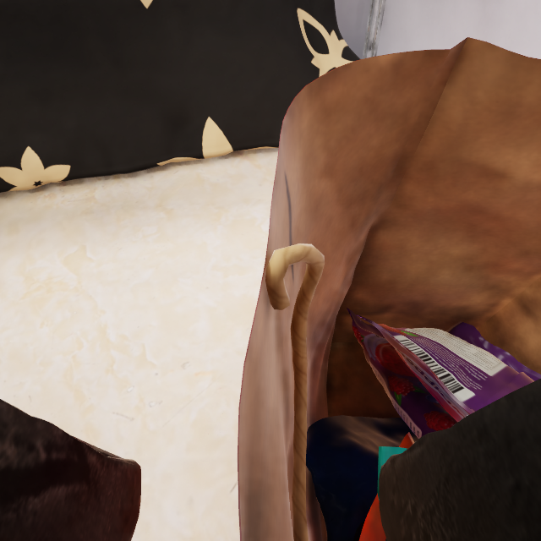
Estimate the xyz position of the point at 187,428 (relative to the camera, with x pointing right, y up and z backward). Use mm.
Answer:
(-65, -122, -316)

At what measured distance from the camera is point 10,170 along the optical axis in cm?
47.5

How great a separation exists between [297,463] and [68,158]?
0.481m

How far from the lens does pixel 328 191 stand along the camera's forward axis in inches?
6.06

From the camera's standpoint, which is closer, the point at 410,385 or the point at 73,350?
the point at 410,385

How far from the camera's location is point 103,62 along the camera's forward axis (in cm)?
45.6

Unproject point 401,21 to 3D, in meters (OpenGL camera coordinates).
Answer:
(0.210, 0.401, -0.656)

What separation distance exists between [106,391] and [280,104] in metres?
0.388

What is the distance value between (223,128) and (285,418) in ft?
1.498

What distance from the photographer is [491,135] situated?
154 millimetres

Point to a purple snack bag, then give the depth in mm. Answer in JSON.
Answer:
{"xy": [439, 356], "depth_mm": 182}

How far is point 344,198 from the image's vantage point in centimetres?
16.7

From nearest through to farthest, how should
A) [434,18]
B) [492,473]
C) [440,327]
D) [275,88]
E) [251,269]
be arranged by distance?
[492,473], [440,327], [251,269], [275,88], [434,18]

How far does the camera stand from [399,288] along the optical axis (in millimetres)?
264

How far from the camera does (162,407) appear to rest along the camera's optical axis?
1.072ft

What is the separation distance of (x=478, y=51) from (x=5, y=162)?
0.504 metres

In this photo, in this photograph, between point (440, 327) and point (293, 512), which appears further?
point (440, 327)

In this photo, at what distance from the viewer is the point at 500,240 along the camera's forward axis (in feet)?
0.715
